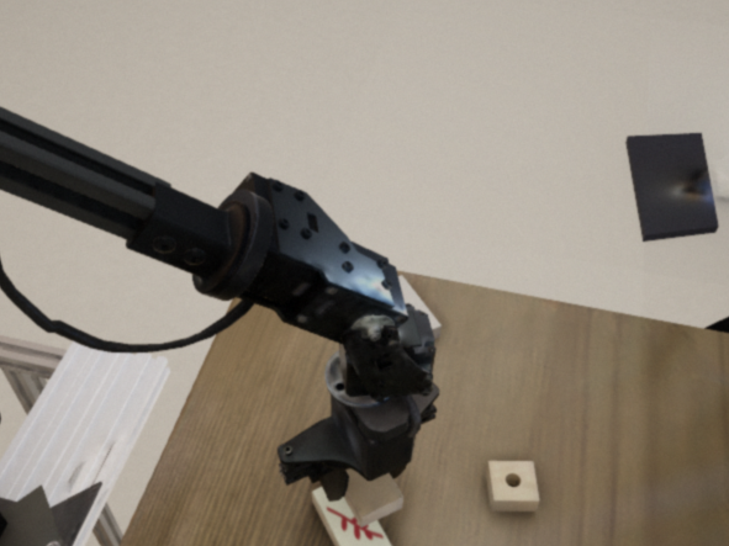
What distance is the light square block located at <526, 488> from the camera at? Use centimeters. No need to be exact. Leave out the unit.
53
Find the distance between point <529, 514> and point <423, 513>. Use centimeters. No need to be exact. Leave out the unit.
7
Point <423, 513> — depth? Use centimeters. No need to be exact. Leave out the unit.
53
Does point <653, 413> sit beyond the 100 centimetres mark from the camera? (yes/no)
no
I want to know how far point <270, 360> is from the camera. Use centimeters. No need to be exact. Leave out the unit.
62
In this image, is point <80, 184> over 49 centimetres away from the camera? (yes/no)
no
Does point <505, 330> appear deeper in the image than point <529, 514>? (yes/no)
yes
